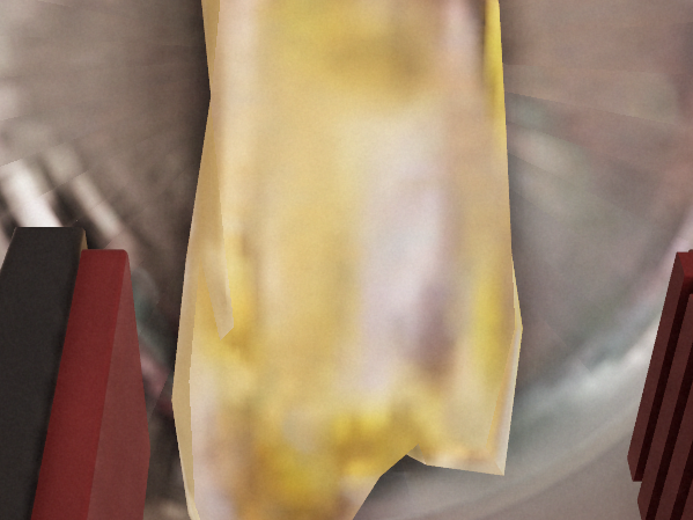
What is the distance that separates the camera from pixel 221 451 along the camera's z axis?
5.58 inches

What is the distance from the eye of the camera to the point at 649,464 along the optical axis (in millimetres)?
98

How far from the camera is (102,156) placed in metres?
0.15

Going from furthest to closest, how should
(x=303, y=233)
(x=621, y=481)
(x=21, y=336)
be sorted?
(x=621, y=481), (x=303, y=233), (x=21, y=336)

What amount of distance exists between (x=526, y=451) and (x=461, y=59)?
0.05 m

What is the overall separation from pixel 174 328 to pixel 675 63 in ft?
0.21

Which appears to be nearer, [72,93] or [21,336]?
[21,336]

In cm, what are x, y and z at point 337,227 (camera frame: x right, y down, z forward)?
(-0.1, -0.3, 13.5)

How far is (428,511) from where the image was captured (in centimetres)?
15.8

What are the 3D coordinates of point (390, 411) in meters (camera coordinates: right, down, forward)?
(0.005, 0.016, 0.143)

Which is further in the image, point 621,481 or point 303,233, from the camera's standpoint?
point 621,481

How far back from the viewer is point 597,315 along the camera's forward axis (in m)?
0.15

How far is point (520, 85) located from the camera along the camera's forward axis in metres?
0.15

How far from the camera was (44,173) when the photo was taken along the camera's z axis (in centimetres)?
15.0

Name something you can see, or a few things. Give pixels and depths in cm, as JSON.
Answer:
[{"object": "wrapped sweet", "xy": [290, 261], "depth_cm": 13.5}]

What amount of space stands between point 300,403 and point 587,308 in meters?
0.04

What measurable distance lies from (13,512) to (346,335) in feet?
0.23

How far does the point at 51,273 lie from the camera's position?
8.6 cm
